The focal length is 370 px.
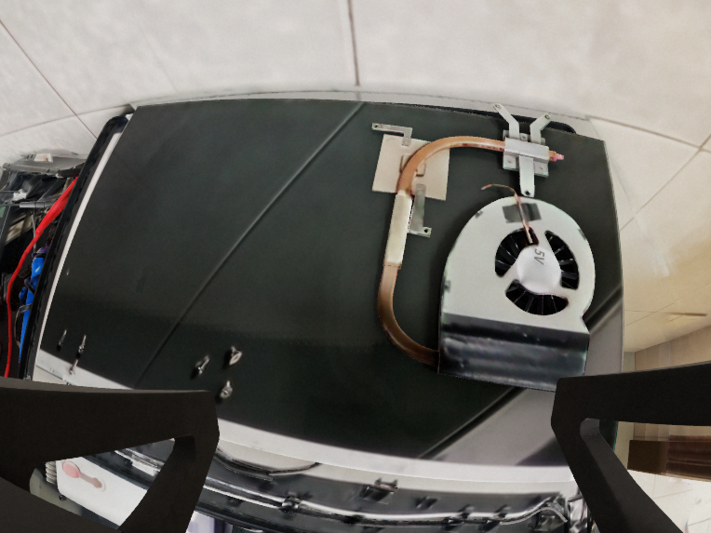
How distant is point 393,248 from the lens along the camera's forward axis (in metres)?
0.163

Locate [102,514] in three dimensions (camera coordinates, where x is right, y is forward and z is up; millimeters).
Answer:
(-162, 160, -157)

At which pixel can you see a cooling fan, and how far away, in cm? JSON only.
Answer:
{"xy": [484, 330], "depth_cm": 14.4}

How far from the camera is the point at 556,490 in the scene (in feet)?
0.424

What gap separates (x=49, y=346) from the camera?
16.6 cm

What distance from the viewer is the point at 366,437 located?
14.1cm

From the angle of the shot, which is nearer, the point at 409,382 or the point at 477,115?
the point at 409,382

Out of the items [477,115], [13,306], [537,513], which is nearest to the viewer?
[537,513]

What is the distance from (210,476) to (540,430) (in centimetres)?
15.0

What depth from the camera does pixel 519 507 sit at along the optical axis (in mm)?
129

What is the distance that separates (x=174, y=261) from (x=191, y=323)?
35 mm

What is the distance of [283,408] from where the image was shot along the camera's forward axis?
0.484 feet

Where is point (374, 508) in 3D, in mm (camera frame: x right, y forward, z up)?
(8, 137, -105)

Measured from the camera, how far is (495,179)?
17.6cm

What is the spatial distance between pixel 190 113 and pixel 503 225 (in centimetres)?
20.2

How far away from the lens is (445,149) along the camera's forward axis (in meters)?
0.183

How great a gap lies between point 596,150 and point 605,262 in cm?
7.2
